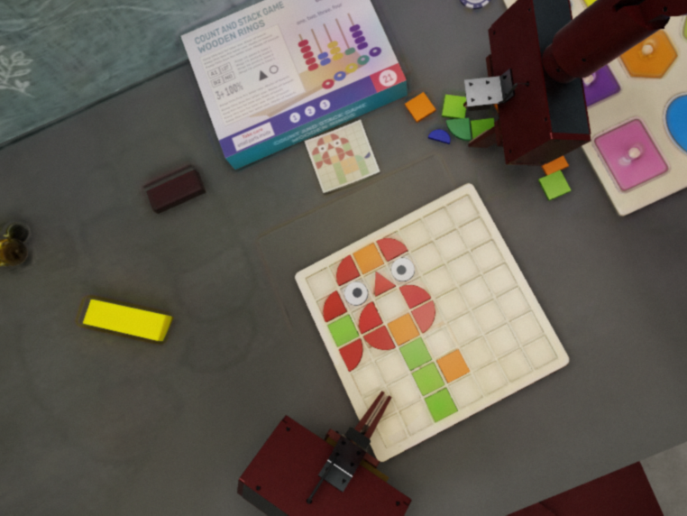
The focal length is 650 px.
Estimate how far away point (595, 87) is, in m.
0.726
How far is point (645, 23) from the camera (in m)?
0.475
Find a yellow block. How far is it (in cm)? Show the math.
Pixel: (132, 317)
Edge pixels: (86, 311), (168, 329)
Apparent size = sqrt((168 - 86)**2 + (329 - 311)**2) = 84 px
Actual size ~ 9.4 cm
Depth = focal length * actual size / apparent size = 650 * 9.4 / 84 = 72.7 cm
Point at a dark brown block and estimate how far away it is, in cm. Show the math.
Pixel: (187, 189)
Edge pixels: (150, 203), (201, 180)
Apparent size = sqrt((201 - 150)**2 + (203 - 180)**2) = 56 px
Actual size ~ 6.4 cm
Depth = focal length * actual size / apparent size = 650 * 6.4 / 56 = 74.3 cm
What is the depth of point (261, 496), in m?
0.578
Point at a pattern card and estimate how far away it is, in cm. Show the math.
Pixel: (340, 157)
Edge pixels: (313, 167), (370, 145)
Apparent size = sqrt((370 - 313)**2 + (167 - 145)**2) = 61 px
Actual size ~ 6.9 cm
Depth = focal length * actual size / apparent size = 650 * 6.9 / 61 = 73.5 cm
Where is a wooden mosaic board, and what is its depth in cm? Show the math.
Pixel: (472, 300)
Edge pixels: (336, 369), (521, 272)
Apparent size = sqrt((521 - 336)**2 + (369 - 272)**2) = 209 px
Actual size ~ 22.2 cm
Depth = focal length * actual size / apparent size = 650 * 22.2 / 209 = 69.0 cm
